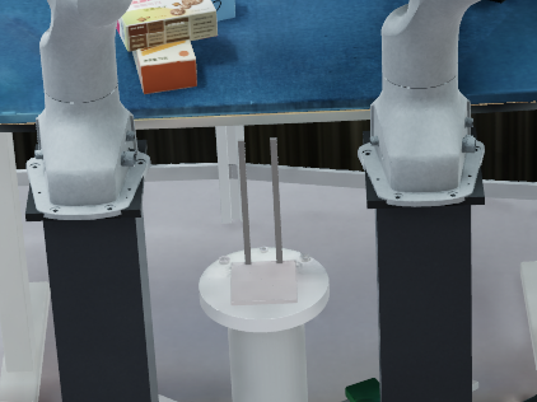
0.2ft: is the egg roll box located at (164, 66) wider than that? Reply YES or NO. YES.
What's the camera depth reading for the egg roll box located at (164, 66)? Around 13.4ft.
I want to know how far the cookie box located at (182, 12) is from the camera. Around 13.5ft.
